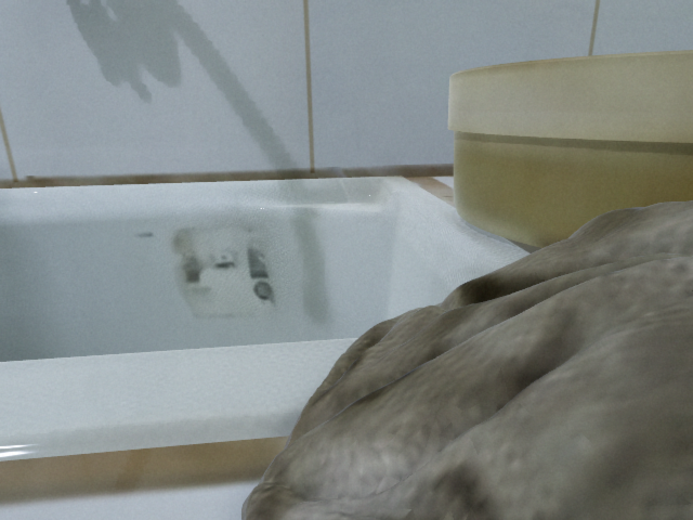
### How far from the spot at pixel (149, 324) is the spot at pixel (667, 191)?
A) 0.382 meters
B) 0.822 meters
A) 0.382 meters

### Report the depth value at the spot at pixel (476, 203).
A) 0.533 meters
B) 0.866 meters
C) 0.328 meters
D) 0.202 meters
D) 0.202 meters

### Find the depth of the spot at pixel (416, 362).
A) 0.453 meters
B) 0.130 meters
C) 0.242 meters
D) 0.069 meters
D) 0.069 meters

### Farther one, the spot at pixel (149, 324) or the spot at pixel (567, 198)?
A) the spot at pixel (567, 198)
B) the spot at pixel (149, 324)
B) the spot at pixel (149, 324)

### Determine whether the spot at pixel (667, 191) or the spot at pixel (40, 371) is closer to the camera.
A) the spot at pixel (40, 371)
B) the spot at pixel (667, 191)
A) the spot at pixel (40, 371)

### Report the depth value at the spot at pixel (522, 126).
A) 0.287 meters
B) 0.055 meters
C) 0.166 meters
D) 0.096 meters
C) 0.166 meters

